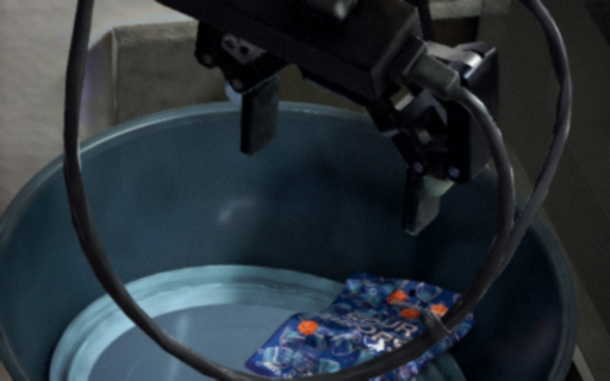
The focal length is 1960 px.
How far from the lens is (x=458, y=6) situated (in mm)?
1223

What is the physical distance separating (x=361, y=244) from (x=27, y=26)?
24.1cm

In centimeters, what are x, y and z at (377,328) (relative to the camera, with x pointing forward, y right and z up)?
(105.2, 3.9, -7.4)

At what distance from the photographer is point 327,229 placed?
111.1 centimetres

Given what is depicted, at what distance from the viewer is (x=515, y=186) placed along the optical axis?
1144mm

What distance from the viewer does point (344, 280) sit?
43.71 inches

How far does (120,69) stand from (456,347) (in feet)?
0.895

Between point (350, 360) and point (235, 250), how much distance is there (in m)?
0.113

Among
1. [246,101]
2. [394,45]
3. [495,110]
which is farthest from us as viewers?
[246,101]

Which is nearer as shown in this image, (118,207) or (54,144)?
(118,207)

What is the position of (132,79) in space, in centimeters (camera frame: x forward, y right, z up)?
(118.5, -10.4, 6.7)

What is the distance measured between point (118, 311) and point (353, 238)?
141mm

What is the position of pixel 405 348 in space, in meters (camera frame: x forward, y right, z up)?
(0.775, 0.040, -0.062)

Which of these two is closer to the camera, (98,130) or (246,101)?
(246,101)

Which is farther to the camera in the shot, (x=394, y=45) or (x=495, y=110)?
(x=495, y=110)

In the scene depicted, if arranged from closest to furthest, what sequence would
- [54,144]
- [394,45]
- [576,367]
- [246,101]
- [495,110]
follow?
[394,45]
[495,110]
[246,101]
[576,367]
[54,144]

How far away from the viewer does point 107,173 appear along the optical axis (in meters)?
1.064

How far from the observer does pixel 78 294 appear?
41.62 inches

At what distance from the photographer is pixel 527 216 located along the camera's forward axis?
2.541 feet

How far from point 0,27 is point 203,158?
16.0 centimetres

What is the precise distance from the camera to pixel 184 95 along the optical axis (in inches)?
47.33

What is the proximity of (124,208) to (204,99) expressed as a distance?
0.150 metres

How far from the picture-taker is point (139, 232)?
3.567 ft
